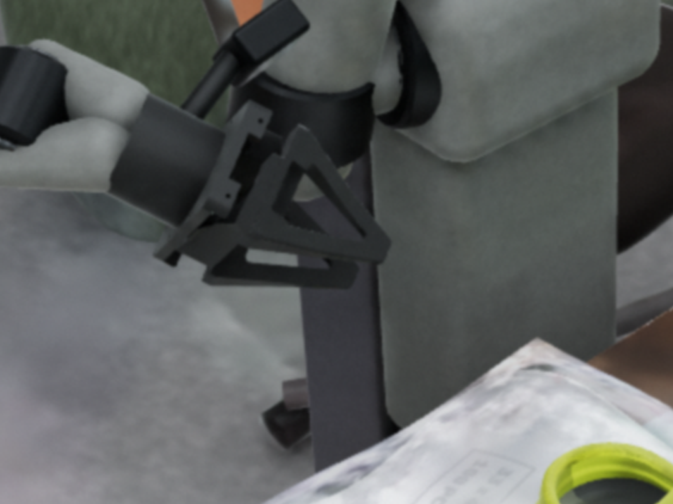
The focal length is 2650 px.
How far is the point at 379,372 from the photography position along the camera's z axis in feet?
6.598

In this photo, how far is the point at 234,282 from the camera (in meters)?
1.414

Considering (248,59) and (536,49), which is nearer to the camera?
(248,59)

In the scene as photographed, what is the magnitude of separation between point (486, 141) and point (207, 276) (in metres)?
0.362

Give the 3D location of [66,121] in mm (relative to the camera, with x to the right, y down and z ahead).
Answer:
(-140, -68, 1382)

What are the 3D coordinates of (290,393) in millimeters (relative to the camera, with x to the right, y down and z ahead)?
(-48, 147, 2757)

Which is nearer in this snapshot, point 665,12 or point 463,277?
point 463,277

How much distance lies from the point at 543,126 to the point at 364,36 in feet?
0.659

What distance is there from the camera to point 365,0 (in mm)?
1623

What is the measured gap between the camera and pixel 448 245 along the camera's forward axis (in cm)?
179.9

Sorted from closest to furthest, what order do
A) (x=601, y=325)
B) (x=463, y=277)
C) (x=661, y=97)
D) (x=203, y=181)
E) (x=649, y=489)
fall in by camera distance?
(x=203, y=181) → (x=649, y=489) → (x=463, y=277) → (x=601, y=325) → (x=661, y=97)

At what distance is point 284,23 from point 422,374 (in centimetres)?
53.3

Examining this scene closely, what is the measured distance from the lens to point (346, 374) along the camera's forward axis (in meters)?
2.050

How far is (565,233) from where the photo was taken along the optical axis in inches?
73.36

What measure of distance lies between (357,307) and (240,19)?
0.542 m

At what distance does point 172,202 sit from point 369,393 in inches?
27.32

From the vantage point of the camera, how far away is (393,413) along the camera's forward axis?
194.5 cm

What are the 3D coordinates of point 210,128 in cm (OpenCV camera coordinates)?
(-6.5, -6.4, 137.4)

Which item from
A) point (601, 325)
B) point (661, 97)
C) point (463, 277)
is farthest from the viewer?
point (661, 97)

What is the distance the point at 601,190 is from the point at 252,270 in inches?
20.32

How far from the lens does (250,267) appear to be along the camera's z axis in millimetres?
1411

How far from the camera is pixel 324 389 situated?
2.090 meters

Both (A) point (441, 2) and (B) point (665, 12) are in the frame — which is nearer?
(A) point (441, 2)
